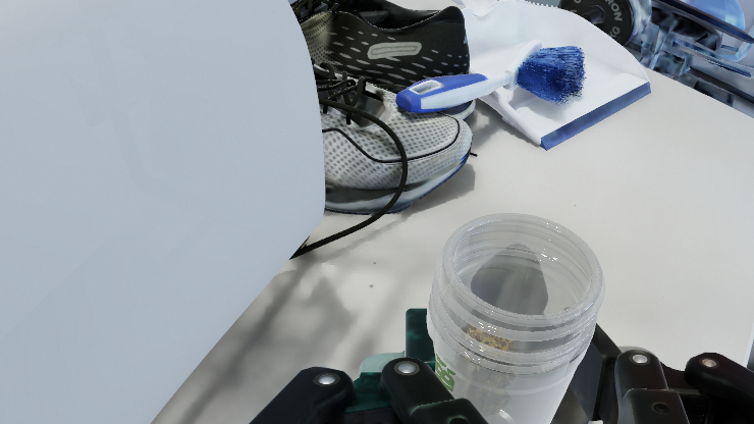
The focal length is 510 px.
**Question:** For the blue hand brush located at column 550, row 73, what's the left/right correction for the gripper in millimetres? Answer in JSON. Count right as positive.
**Answer:** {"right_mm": 118}

**Question:** From the fingertips, how far forward (along the gripper axis) is the blue hand brush located at column 550, row 73 in millimetres? Answer in JSON.
**Answer:** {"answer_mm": 341}

